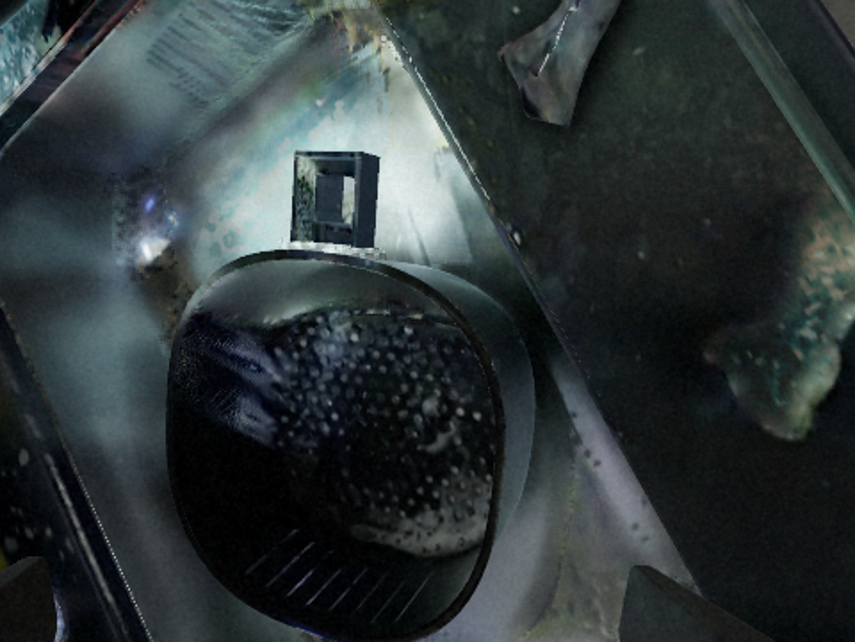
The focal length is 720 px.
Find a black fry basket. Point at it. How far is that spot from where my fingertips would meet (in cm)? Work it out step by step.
Where the fingertips would meet: at (338, 592), depth ≈ 11.3 cm
Black fry basket: at (305, 480), depth ≈ 52.6 cm
Ahead = object depth - fingertip depth = 52.6 - 11.3 = 41.3 cm
Right of the fingertips ≈ -3.6 cm
Down from the fingertips ≈ 7.4 cm
Distance = √(ahead² + right² + down²) = √(41.3² + (-3.6)² + 7.4²) = 42.1 cm
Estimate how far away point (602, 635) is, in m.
0.441
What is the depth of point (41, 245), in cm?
50.6
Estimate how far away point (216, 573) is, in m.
0.440
